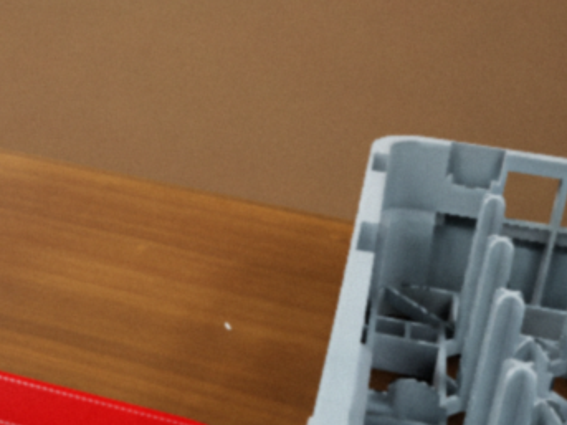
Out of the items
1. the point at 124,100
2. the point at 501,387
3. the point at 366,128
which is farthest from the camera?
the point at 124,100

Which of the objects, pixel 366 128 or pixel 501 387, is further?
pixel 366 128

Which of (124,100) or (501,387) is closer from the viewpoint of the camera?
(501,387)

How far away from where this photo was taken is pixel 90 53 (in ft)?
2.193

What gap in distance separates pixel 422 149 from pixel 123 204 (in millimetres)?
238

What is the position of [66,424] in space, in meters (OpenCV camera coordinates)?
(-0.091, 0.089, 0.384)

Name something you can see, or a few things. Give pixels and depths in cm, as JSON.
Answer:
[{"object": "grey dishwasher rack", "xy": [556, 305], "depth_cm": 52.6}]

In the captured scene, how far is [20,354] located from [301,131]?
0.275 meters

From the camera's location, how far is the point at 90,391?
16.75 inches

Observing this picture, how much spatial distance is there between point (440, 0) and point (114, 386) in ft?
1.069

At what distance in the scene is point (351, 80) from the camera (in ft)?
2.044

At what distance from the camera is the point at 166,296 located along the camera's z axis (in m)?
0.519

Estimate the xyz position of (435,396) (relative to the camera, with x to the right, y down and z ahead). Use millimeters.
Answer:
(65, 78, 395)

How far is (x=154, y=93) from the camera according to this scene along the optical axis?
2.182 feet

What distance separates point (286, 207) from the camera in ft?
2.182

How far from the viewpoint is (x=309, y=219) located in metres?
0.650

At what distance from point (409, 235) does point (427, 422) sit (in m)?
0.132

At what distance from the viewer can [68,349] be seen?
0.456 meters
